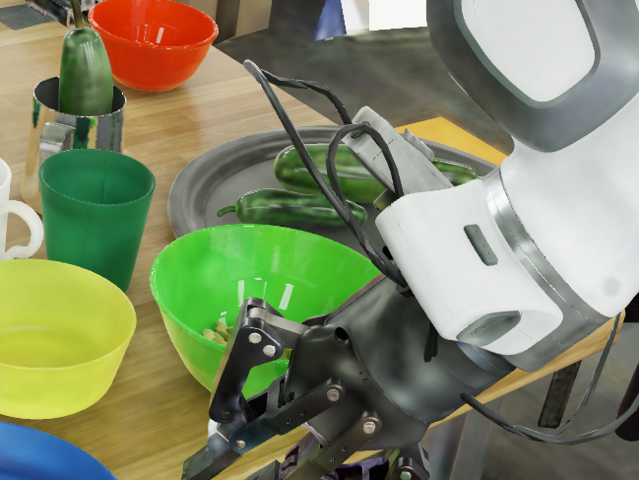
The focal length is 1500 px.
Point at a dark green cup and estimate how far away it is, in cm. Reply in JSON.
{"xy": [81, 223], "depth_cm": 96.4}
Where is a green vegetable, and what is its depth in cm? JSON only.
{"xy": [80, 82], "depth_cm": 106.4}
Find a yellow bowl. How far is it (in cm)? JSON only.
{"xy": [7, 314], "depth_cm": 95.8}
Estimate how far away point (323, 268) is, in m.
1.001
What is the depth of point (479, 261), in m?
0.639
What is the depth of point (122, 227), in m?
0.973
